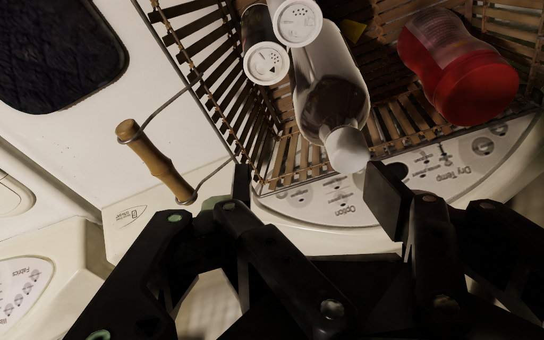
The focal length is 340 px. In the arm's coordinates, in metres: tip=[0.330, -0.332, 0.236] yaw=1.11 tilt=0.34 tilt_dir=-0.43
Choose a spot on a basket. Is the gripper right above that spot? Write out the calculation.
Basket: pixel (129, 133)
Spot straight below the gripper: (267, 4)
Gap right in the picture ≈ -0.122 m
Gap up in the picture ≈ -0.057 m
Picture right, in the arm's axes = (cos(yaw), sin(yaw)) = (cos(1.11), sin(1.11)) = (0.445, 0.896)
Picture up, in the arm's axes = (-sin(yaw), cos(yaw)) = (-0.896, 0.445)
Move = gap right × picture right + gap up × picture up = -0.122 × (0.445, 0.896) + (-0.057) × (-0.896, 0.445) = (-0.003, -0.135) m
Goal = tip + move = (0.330, -0.332) + (-0.003, -0.135) = (0.327, -0.467) m
Distance to move = √((-0.003)² + (-0.135)²) = 0.135 m
Lined up (within 0.02 m)? 0.135 ≥ 0.02, so no
